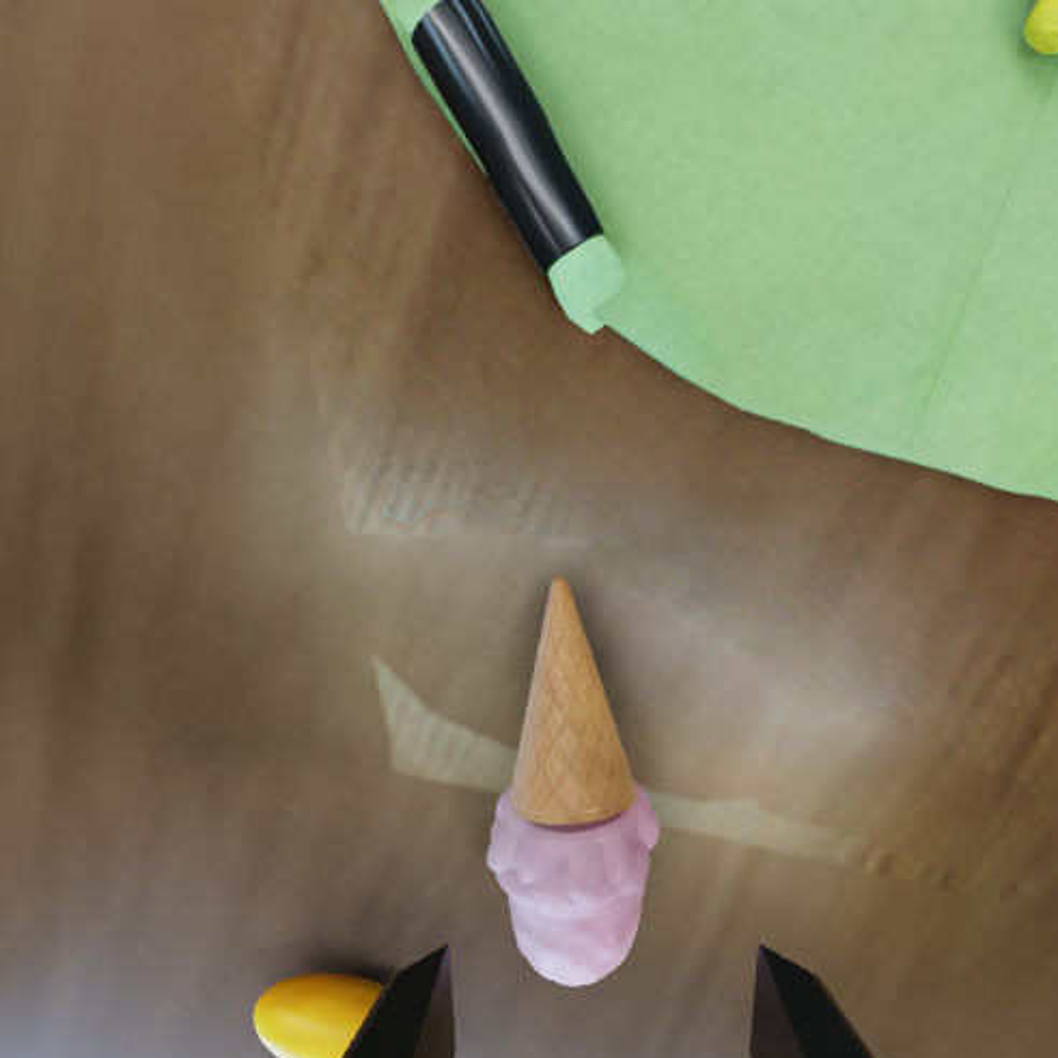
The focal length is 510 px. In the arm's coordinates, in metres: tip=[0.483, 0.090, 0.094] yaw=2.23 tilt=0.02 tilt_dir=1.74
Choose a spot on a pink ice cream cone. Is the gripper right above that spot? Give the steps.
Pink ice cream cone: pixel (567, 850)
Spot straight below the gripper: (598, 905)
Error right in the image ≈ -0.007 m
Error up in the image ≈ 0.014 m
Image right, in the arm's axes = (cos(yaw), sin(yaw)) = (cos(2.23), sin(2.23)) = (-0.612, 0.790)
Image up, in the arm's axes = (-sin(yaw), cos(yaw)) = (-0.790, -0.612)
Move = error right * image right + error up * image up = -0.007 * (-0.612, 0.790) + 0.014 * (-0.790, -0.612) = (-0.007, -0.014) m
Goal = tip + move = (0.483, 0.090) + (-0.007, -0.014) = (0.476, 0.076) m
Distance to move = sqrt((-0.007)^2 + (-0.014)^2) = 0.016 m
Lined up (within 0.02 m)? 0.016 < 0.02, so yes
